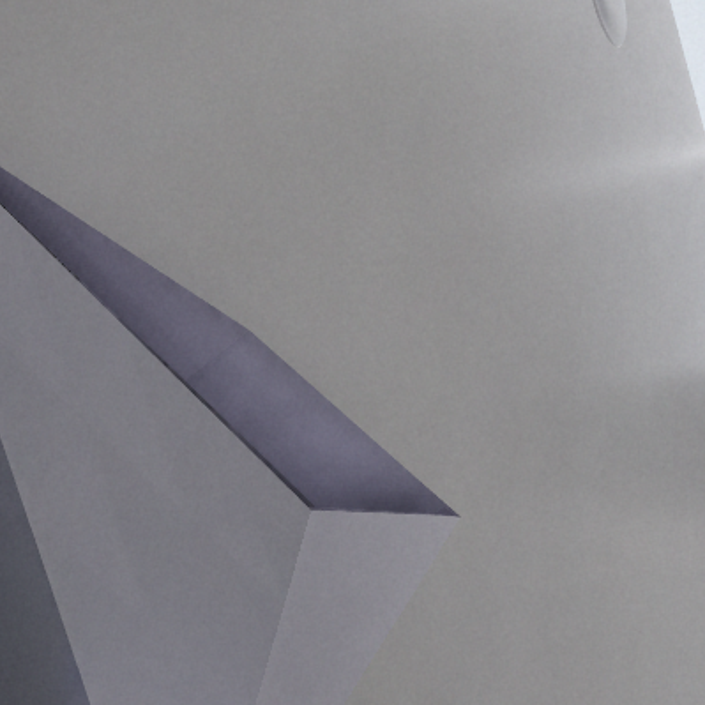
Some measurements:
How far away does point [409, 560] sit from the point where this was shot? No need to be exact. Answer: Around 5 in
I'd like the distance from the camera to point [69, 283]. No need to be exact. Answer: Around 3 in
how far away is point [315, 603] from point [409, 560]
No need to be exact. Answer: Around 1 in
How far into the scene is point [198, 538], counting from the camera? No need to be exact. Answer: Around 3 in
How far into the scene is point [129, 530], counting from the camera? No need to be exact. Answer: Around 3 in
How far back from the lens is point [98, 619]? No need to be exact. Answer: Around 3 in
